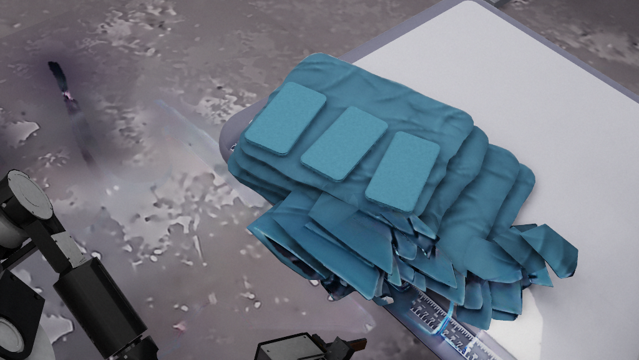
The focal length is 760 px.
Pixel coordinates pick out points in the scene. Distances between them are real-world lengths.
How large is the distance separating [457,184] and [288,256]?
227 mm

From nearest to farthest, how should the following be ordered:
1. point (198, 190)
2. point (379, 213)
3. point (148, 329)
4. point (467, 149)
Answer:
1. point (379, 213)
2. point (467, 149)
3. point (148, 329)
4. point (198, 190)

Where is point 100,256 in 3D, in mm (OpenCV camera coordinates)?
(-510, 178, 1762)

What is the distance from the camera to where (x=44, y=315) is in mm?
1648

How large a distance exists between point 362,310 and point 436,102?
84.6 cm

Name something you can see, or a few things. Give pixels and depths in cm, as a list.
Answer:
- teal rounded rectangle (367, 130): 92.4 cm

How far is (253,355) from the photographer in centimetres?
162.9

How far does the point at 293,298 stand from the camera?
1734 millimetres

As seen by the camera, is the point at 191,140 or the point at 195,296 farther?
the point at 191,140

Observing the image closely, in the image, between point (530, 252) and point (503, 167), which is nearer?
point (530, 252)

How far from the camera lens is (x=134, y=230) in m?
1.82

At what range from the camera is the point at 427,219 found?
87.5 centimetres

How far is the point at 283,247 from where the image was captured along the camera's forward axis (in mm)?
866

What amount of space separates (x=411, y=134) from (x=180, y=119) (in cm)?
125.0

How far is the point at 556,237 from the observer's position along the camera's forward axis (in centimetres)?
86.9

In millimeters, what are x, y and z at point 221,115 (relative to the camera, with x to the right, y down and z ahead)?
(-272, -180, 2109)

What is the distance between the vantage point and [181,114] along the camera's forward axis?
6.876 feet

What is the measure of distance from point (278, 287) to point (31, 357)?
1202mm
